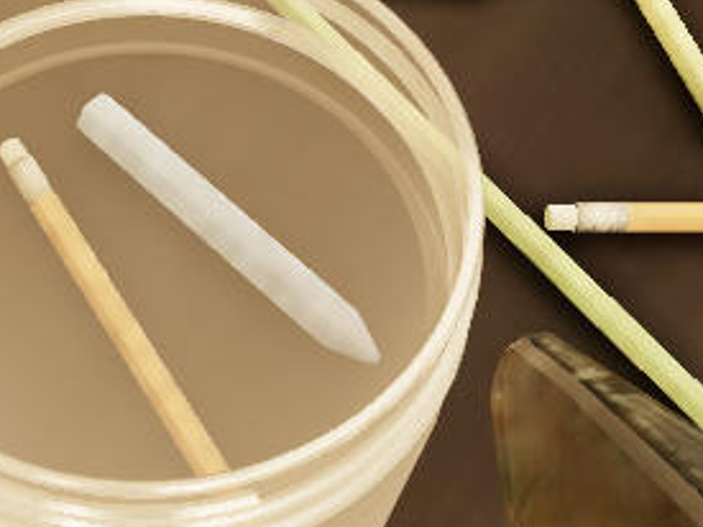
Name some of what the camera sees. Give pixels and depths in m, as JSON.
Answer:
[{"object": "clear plastic jar", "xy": [205, 298], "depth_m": 0.177}]

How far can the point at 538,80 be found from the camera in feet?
1.21

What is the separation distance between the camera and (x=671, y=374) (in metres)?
0.32

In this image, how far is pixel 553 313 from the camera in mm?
333

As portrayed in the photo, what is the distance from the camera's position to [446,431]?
0.31 metres

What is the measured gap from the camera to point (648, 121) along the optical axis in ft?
1.20

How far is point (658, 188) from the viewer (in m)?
0.36
